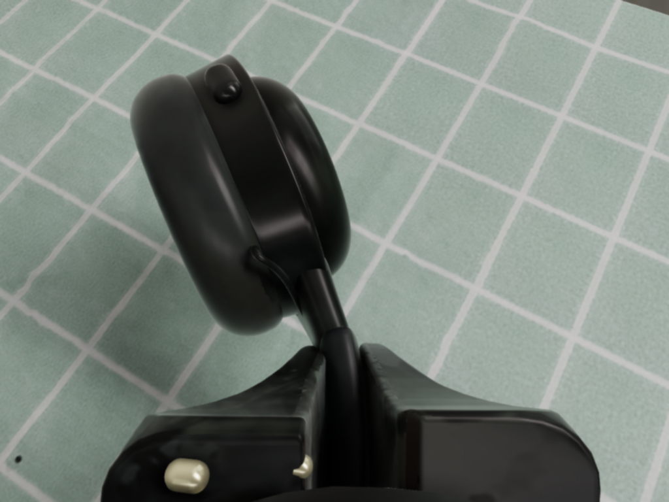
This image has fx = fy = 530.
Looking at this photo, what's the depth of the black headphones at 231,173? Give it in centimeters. 10.9
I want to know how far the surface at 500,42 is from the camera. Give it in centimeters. 26.2
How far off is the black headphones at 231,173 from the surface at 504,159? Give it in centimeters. 15.9
